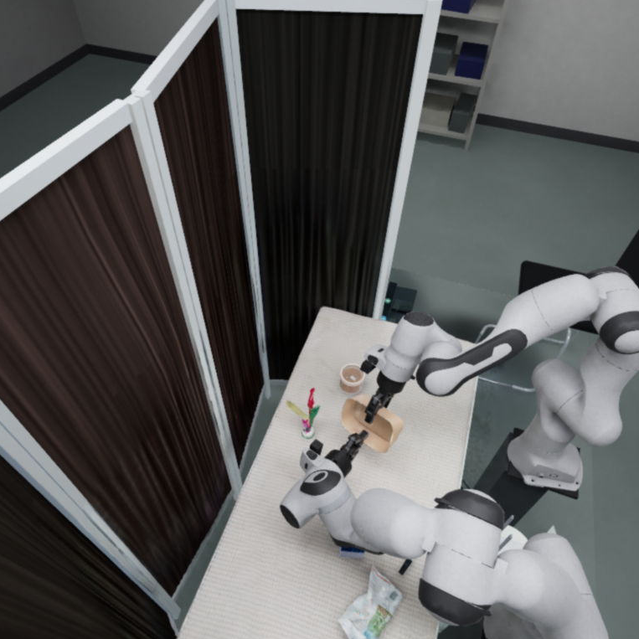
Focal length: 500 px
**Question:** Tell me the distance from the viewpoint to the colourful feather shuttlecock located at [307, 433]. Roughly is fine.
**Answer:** Looks like 1.6 metres.

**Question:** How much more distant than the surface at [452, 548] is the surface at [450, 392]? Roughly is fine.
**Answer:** The surface at [450, 392] is farther by 0.3 metres.

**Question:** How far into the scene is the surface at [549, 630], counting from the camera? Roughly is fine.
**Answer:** Close to 0.9 metres.

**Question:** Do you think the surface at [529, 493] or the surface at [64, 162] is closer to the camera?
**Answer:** Should be the surface at [64, 162].

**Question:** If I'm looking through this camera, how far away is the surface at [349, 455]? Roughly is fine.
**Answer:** I'd estimate 1.4 metres.

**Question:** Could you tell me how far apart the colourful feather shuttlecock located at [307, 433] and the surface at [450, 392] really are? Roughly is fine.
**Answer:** My estimate is 0.6 metres.

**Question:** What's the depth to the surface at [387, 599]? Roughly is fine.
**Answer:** It's about 1.3 metres away.

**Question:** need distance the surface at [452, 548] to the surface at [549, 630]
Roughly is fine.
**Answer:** Around 0.3 metres, point to point.

